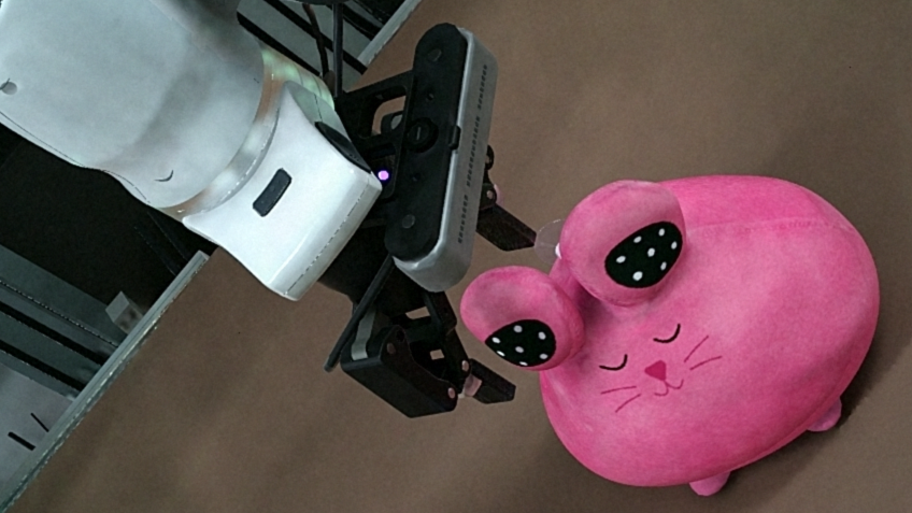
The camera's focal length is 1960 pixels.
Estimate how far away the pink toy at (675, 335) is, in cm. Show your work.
Physical size: about 19.2 cm
Edge pixels: (554, 429), (837, 210)
Size in the image = sqrt((837 - 554)^2 + (429 - 210)^2) = 358 px
Depth = focal length * physical size / size in the image = 1960 * 19.2 / 358 = 105.1 cm
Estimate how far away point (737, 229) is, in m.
1.01
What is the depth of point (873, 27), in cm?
117.0
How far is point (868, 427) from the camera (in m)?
1.04
